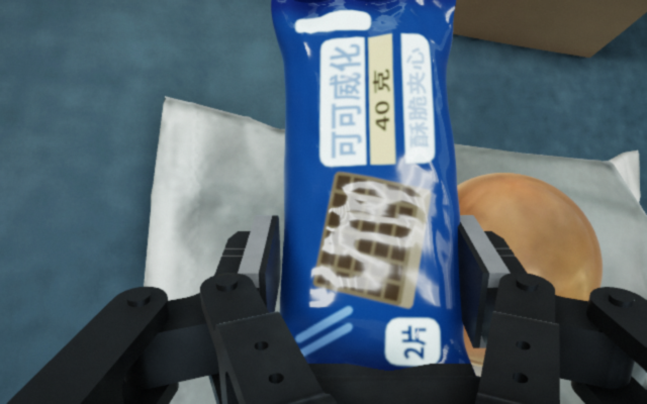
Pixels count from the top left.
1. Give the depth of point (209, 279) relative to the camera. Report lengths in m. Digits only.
0.128
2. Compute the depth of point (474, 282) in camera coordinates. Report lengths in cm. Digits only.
14.0
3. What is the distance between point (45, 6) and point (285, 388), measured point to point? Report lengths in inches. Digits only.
11.3
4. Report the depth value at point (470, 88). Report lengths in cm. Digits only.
34.0
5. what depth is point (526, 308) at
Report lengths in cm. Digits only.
11.7
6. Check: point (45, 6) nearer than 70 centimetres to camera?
yes
